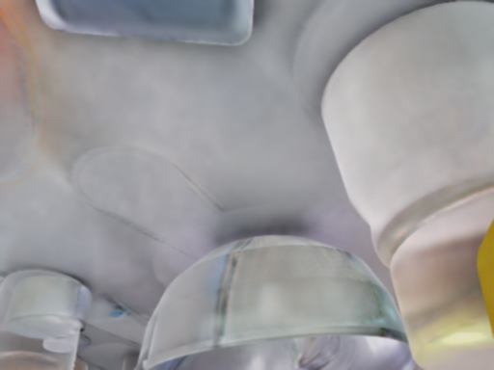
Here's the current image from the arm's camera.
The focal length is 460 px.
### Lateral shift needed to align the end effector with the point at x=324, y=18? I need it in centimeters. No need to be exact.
Right by 4 centimetres

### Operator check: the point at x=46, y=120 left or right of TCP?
Left

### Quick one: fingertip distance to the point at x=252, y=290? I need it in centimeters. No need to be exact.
18 centimetres

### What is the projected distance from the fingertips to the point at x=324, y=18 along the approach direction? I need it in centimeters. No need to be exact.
13 centimetres

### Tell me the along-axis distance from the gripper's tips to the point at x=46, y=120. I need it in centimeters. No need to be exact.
14 centimetres

